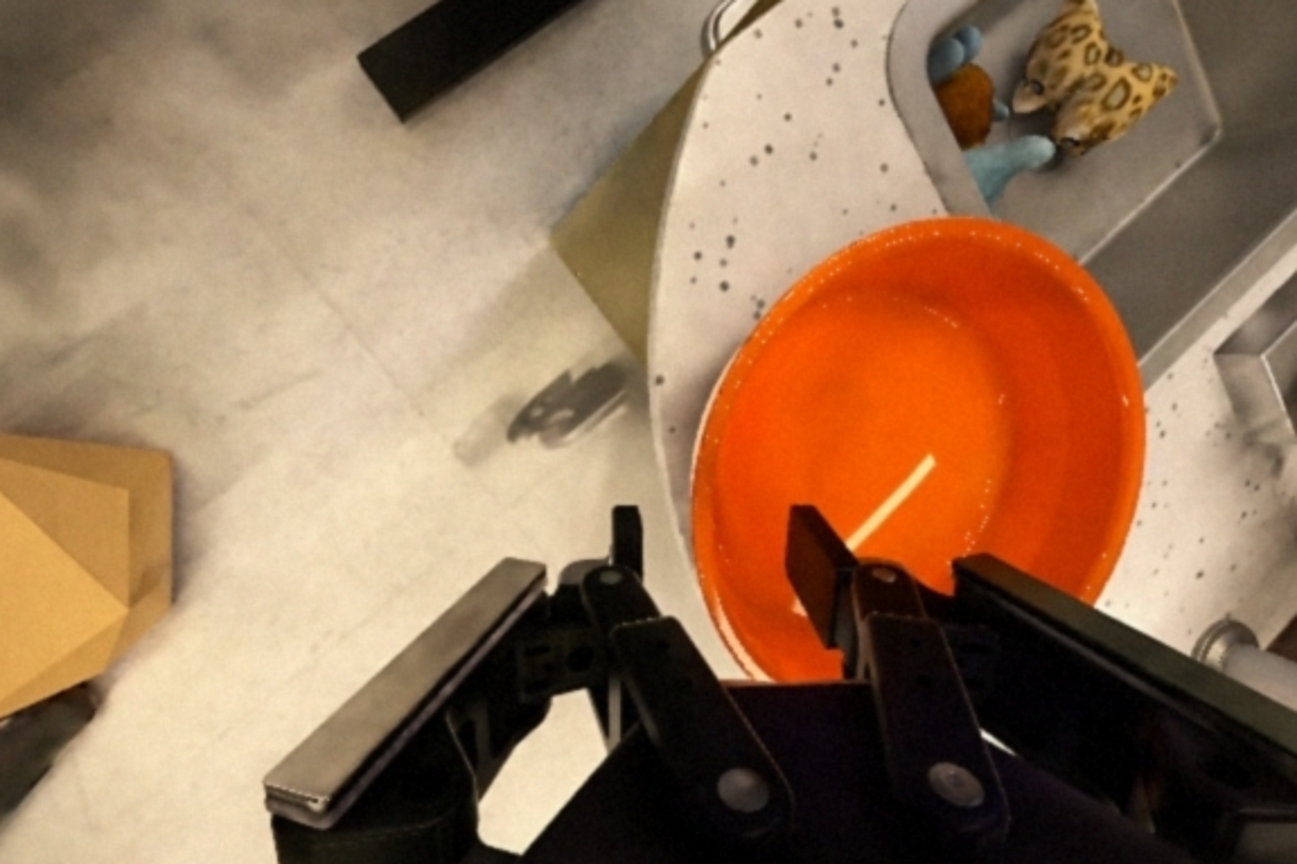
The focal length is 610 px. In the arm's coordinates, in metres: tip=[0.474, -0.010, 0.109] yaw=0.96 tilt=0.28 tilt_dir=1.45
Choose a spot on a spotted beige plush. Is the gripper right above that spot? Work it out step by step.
Spotted beige plush: at (1104, 107)
Going straight down, the gripper lands at: (693, 518)
Offset right in the image: about 0.217 m
Offset up in the image: about 0.157 m
Image right, in the arm's axes = (cos(yaw), sin(yaw)) = (cos(0.96), sin(0.96)) = (0.574, 0.819)
Image up, in the arm's axes = (-sin(yaw), cos(yaw)) = (-0.819, 0.574)
Move = offset right * image right + offset up * image up = 0.217 * (0.574, 0.819) + 0.157 * (-0.819, 0.574) = (-0.004, 0.268) m
Goal = tip + move = (0.474, -0.010) + (-0.004, 0.268) = (0.470, 0.258) m
Length of the move = sqrt((-0.004)^2 + 0.268^2) = 0.268 m
Lined up (within 0.02 m)? 0.268 >= 0.02, so no
